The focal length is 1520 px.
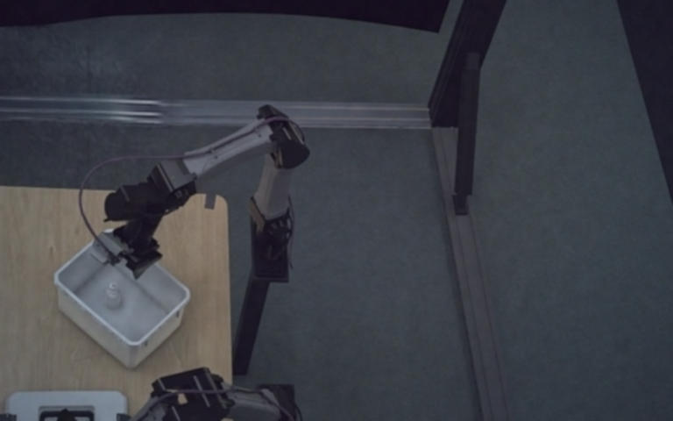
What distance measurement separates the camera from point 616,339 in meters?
4.100

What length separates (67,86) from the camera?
14.013 feet

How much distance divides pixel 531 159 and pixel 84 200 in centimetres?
153.7

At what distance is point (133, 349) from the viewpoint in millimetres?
3060

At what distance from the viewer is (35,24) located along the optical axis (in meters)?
4.362

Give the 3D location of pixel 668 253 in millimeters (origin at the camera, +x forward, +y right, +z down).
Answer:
(4285, 935, 122)

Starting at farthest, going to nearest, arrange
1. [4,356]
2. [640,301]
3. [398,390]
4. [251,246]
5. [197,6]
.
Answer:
[197,6]
[640,301]
[398,390]
[251,246]
[4,356]

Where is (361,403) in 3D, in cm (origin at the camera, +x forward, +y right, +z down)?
(387.0, 6.4, 49.2)

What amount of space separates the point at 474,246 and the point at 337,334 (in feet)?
1.581

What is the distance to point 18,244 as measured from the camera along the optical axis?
3259 millimetres

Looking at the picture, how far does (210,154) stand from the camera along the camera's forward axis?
292.4 centimetres

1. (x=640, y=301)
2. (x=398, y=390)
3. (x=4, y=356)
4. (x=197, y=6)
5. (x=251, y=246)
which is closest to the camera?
(x=4, y=356)

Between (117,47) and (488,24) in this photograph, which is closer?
(488,24)

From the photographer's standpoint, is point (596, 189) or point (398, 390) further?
point (596, 189)

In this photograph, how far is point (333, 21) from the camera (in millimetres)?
4561

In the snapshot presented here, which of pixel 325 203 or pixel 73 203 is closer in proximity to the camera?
pixel 73 203

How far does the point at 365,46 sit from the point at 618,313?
3.598 feet

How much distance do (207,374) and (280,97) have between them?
1.716 m

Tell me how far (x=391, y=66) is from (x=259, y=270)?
1.372 metres

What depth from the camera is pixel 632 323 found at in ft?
13.574

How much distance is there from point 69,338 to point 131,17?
1.535m

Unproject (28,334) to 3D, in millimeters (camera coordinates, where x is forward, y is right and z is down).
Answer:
(3147, -637, 257)

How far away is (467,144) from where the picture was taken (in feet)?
13.602
